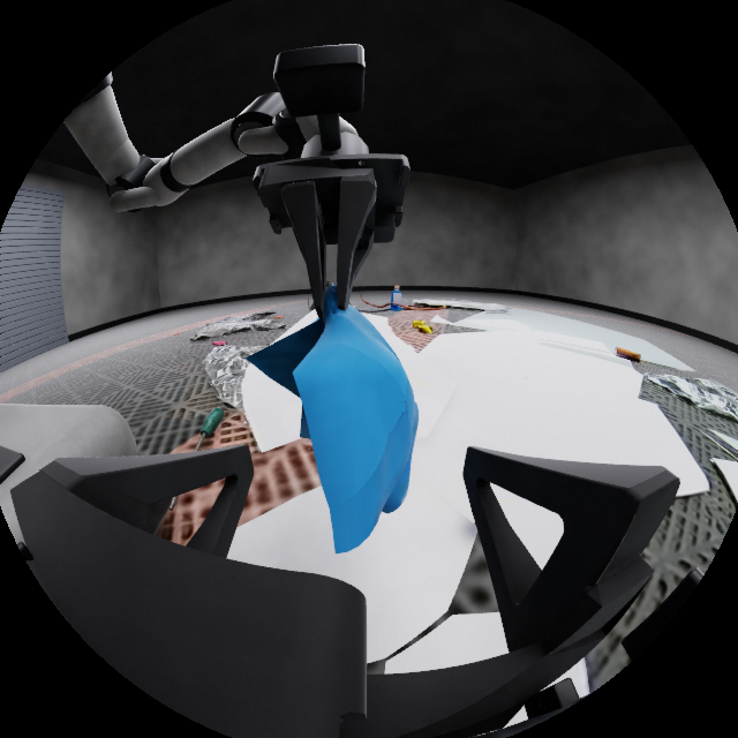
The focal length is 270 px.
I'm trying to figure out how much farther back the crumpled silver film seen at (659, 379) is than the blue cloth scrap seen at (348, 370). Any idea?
47.7 cm behind.

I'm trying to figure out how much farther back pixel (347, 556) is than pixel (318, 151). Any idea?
10.1 cm behind.

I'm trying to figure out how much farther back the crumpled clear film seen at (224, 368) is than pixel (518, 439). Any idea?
40.7 cm behind.

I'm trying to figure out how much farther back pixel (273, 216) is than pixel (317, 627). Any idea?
16.1 cm behind.

